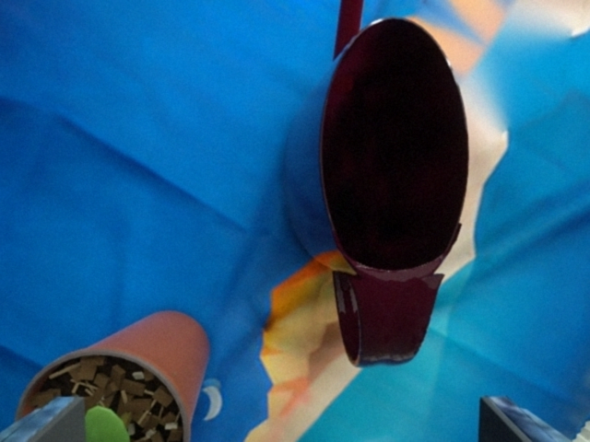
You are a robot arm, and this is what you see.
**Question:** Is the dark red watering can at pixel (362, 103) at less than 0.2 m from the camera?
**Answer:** no

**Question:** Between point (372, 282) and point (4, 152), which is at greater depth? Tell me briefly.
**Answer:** Point (4, 152), I'd say.

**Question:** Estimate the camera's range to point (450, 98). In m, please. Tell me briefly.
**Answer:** The camera is 0.134 m from point (450, 98).

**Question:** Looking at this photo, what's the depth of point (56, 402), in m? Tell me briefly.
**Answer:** Close to 0.062 m.

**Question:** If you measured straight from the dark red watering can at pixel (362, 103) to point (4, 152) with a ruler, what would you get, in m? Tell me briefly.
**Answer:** About 0.340 m apart.

